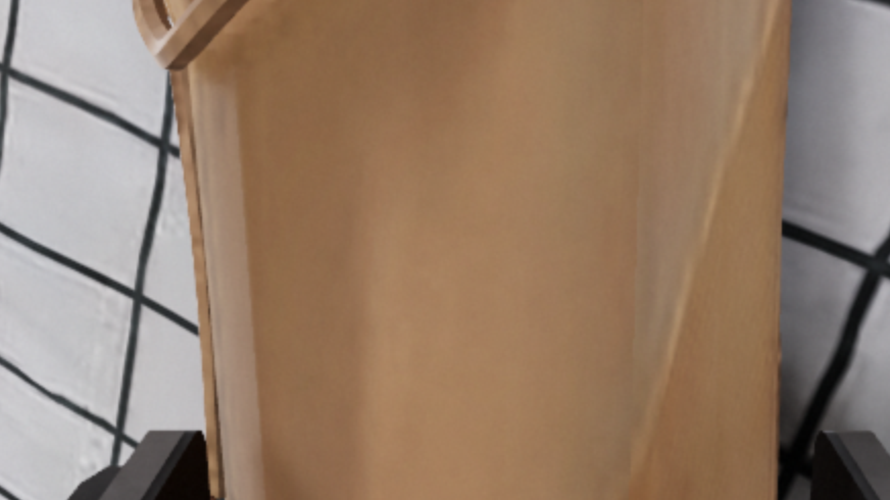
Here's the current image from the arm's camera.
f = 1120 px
How far away along the pointing direction is the point at x=178, y=103 from the gripper fingertips? Tell me briefly.
Looking down the gripper's axis, the fingertips are behind the point at x=178, y=103 by 3.2 cm.
Is the point at x=186, y=172 left or right of the robot hand? Tell me briefly.
Horizontally, the point at x=186, y=172 is offset from the gripper to the left.
How far in front of the end effector tip, along its axis, is the point at x=186, y=172? Tell me briefly.
The along-axis distance from the fingertips to the point at x=186, y=172 works out to 3.2 cm.
Gripper aimed at the point at x=178, y=103, within 5.1 cm?
No.
